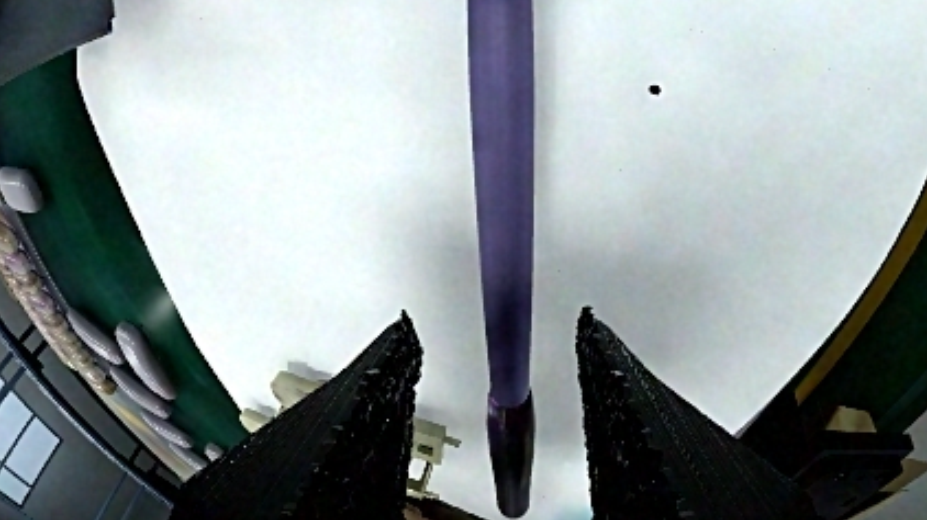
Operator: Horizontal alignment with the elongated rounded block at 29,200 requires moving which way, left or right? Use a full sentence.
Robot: To grasp the elongated rounded block at 29,200, the jaws have to slide left.
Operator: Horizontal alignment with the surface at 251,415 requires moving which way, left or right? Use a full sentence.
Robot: To grasp the surface at 251,415, the jaws have to slide left.
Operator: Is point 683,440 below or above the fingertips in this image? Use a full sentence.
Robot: Point 683,440 appears below the fingertips in the image.
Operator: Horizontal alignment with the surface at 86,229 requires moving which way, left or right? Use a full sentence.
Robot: To grasp the surface at 86,229, the jaws have to slide left.
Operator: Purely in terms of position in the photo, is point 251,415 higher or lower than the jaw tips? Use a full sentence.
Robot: Point 251,415 is lower in the photo.
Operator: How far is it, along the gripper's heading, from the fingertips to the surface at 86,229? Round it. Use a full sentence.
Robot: Ignoring sideways offset, the surface at 86,229 is ahead of the fingertips along the tool axis by 4 in.
